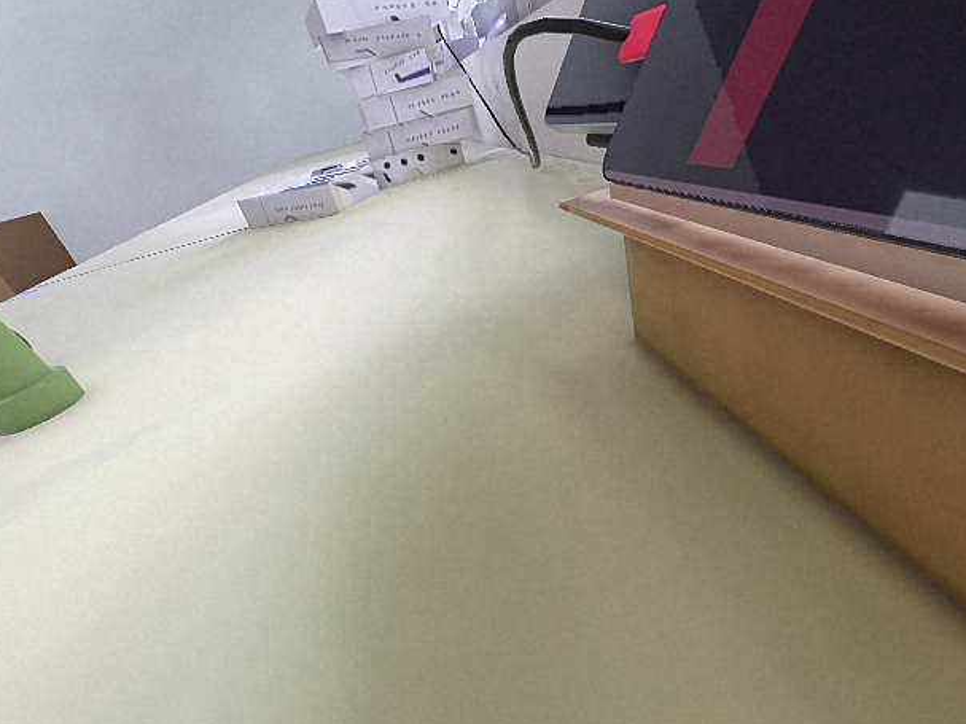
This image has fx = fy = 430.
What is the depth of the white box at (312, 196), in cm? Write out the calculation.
Actual span ≈ 16.0 cm
Edges: (242, 211), (377, 184)
Span in pixels = √((377 - 242)² + (211 - 184)²) = 138 px
Distance from the camera = focal length × actual span / span in pixels = 430 × 16.0 / 138 = 49.9 cm
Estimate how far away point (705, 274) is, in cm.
9.3
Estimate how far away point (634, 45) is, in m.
0.113
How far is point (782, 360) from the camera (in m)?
0.079
